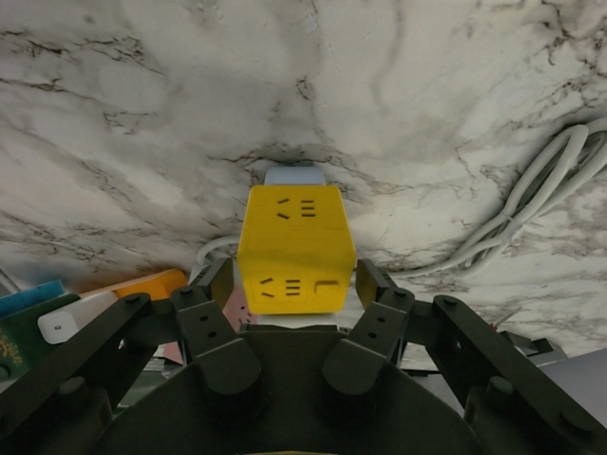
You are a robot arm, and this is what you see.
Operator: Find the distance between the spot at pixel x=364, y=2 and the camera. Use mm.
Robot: 117 mm
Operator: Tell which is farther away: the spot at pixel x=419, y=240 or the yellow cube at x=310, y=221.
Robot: The spot at pixel x=419, y=240
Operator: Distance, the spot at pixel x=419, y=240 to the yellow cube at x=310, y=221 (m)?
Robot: 0.165 m
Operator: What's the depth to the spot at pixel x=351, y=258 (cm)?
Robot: 12.0 cm
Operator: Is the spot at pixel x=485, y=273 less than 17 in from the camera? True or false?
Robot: True
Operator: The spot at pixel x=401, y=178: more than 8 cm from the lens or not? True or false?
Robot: True
